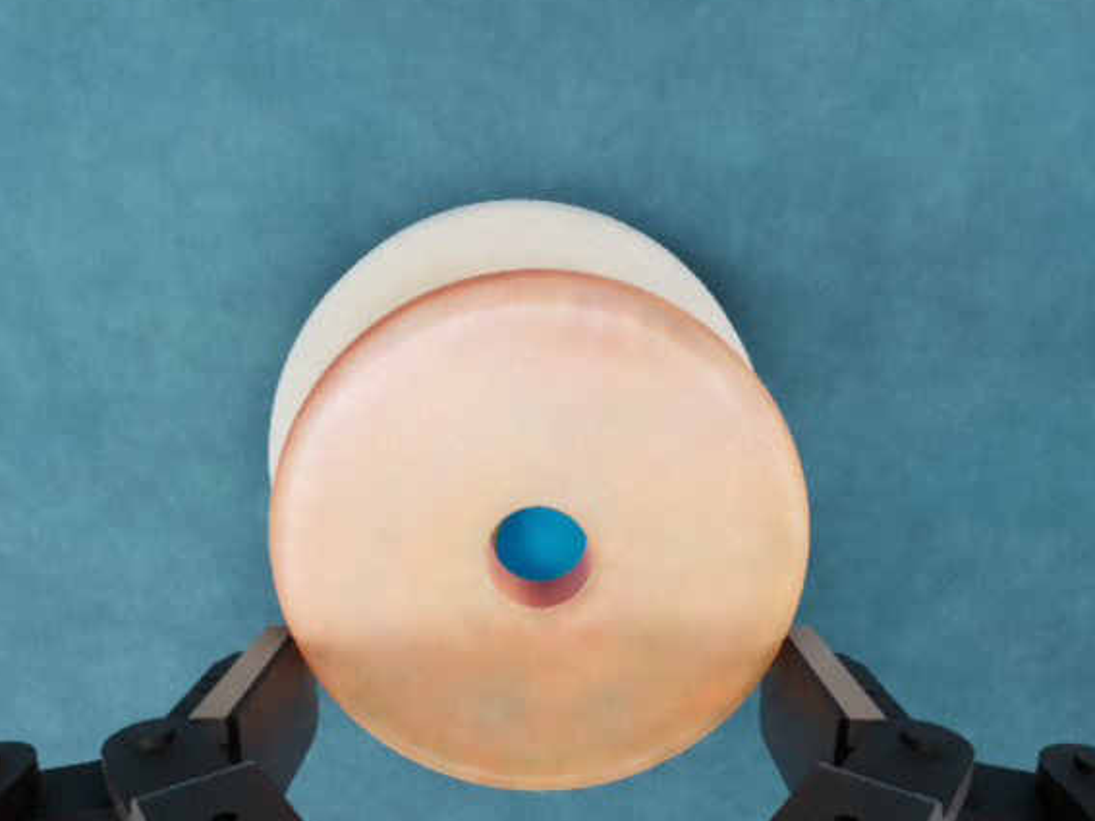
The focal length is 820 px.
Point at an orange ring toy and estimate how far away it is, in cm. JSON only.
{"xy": [435, 462], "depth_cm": 12.6}
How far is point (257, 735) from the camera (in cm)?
11.8
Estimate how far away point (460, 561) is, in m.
0.131
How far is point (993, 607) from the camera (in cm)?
21.5
